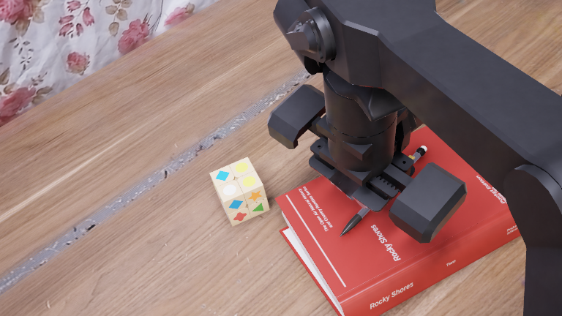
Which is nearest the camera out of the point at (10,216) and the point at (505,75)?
the point at (505,75)
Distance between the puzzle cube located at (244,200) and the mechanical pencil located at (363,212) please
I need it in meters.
approx. 0.136 metres
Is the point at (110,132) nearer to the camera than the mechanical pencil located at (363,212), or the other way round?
the mechanical pencil located at (363,212)
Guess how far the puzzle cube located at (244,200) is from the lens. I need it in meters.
approx. 0.637 metres
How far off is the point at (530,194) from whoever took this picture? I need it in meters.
approx. 0.225 metres
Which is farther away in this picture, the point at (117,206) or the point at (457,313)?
the point at (117,206)
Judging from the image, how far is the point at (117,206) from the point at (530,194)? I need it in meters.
approx. 0.574 metres
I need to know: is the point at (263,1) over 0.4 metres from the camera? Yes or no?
yes
